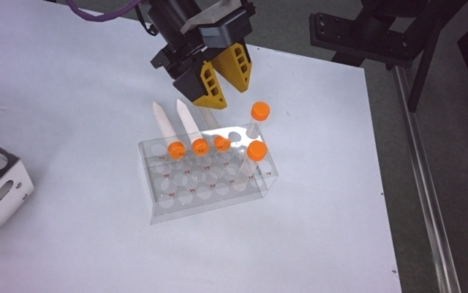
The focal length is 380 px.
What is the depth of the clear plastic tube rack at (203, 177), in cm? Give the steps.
Real span ≈ 16.1 cm
Edge pixels: (140, 184), (269, 153)
Span in pixels = sqrt((269 - 140)^2 + (184 - 153)^2) = 133 px
Distance from the camera = focal length * real span / span in pixels = 380 * 16.1 / 133 = 46.0 cm
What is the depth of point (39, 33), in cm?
57.5
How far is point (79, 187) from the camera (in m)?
0.470
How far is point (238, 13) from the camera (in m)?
0.386
